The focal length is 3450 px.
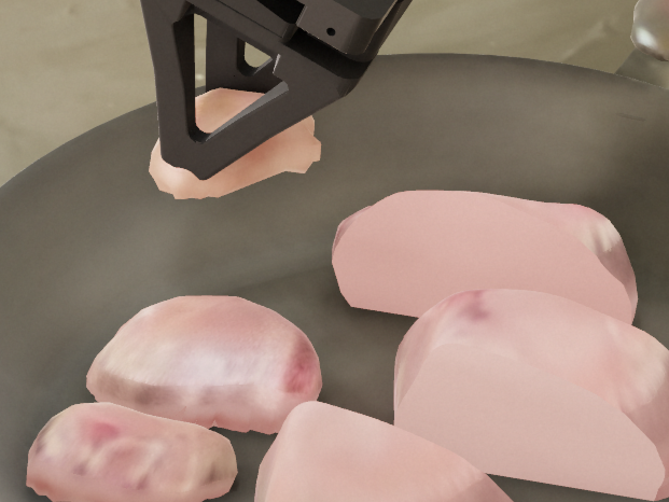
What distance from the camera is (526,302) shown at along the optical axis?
948mm

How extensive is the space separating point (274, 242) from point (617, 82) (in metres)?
0.12

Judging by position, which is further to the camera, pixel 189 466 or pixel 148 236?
pixel 148 236

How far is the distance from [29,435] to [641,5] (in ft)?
0.79

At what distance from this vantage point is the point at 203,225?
1.06 meters

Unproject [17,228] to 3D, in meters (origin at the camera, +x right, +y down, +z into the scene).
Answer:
(-0.094, -0.007, 1.019)

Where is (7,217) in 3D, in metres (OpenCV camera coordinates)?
(-0.097, -0.010, 1.017)

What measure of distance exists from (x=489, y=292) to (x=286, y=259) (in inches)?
4.64

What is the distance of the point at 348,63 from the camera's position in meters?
0.93

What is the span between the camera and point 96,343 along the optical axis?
1.02 meters

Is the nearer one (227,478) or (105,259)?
(227,478)

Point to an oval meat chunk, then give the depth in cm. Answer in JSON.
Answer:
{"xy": [155, 456], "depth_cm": 94.8}

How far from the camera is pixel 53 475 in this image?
37.63 inches

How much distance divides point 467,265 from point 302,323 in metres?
0.05

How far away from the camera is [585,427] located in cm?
93.8

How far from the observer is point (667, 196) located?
1.04 meters

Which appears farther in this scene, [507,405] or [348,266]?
[348,266]

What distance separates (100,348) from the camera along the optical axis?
3.357ft
